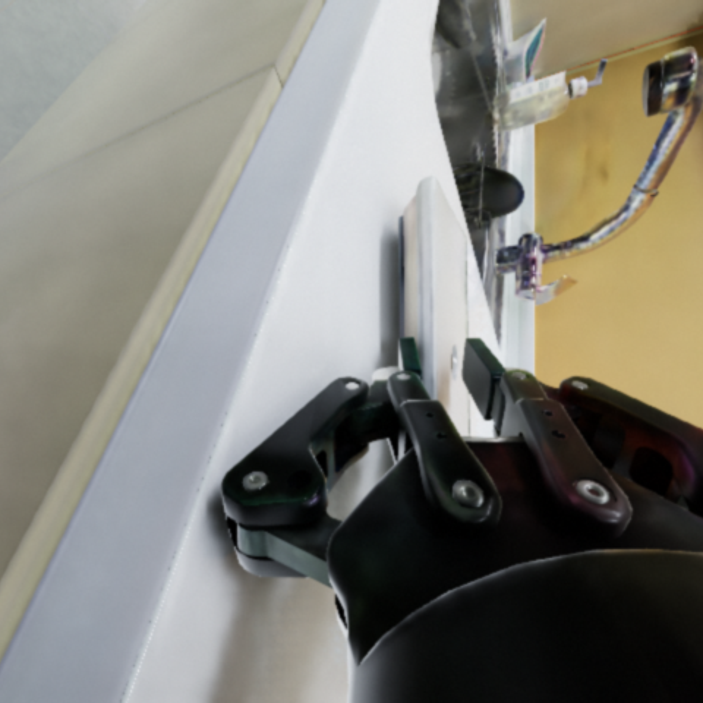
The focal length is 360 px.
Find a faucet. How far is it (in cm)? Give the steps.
Location: (514, 258)
Endpoints: (495, 266), (541, 266)
Span in pixels = 541 - 495 = 46 px
True span ≈ 7.9 cm
Depth = focal length · true span / span in pixels = 360 · 7.9 / 46 = 61.8 cm
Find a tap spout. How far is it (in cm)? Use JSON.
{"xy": [687, 73], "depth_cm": 39.9}
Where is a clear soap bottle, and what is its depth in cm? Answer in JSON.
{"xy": [536, 94], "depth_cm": 76.9}
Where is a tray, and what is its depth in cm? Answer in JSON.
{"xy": [409, 267], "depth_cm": 17.2}
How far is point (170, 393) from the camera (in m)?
0.106
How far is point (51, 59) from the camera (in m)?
0.753
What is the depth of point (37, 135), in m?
0.536
